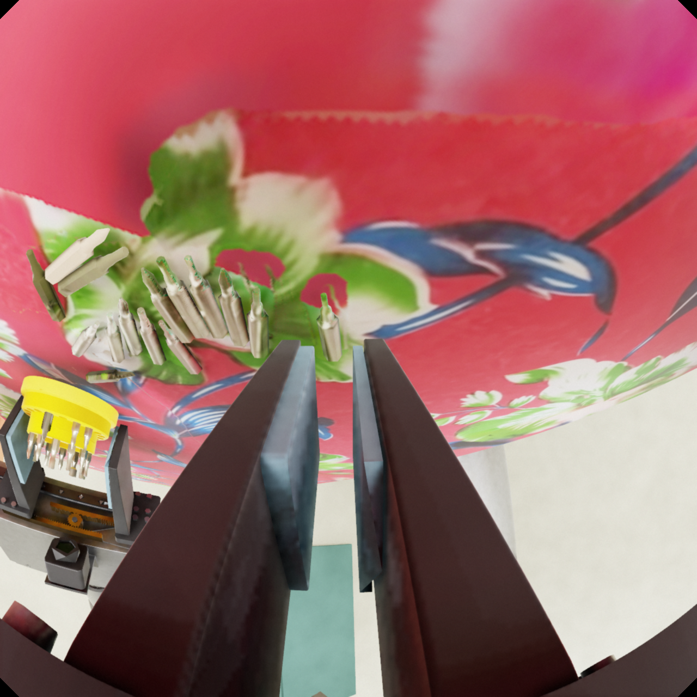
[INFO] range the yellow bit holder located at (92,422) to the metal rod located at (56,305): 85 millimetres
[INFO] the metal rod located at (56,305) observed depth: 58 millimetres
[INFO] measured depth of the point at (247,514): 27 millimetres
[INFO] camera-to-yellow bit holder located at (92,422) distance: 115 millimetres
